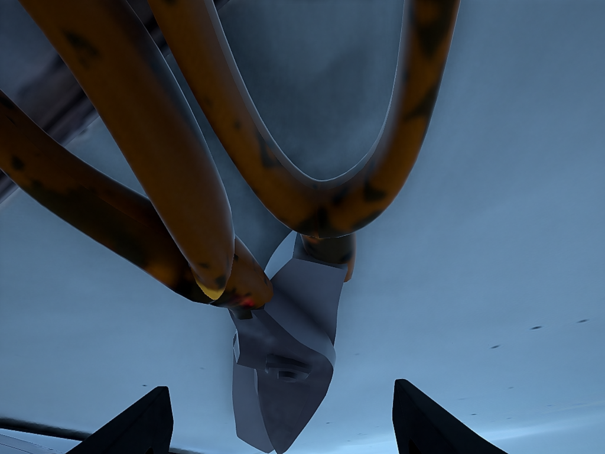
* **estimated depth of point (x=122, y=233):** 73 millimeters.
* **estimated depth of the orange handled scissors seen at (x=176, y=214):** 57 millimeters.
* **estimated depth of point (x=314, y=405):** 140 millimeters.
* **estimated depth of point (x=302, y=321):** 99 millimeters.
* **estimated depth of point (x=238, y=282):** 78 millimeters.
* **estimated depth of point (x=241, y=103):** 62 millimeters.
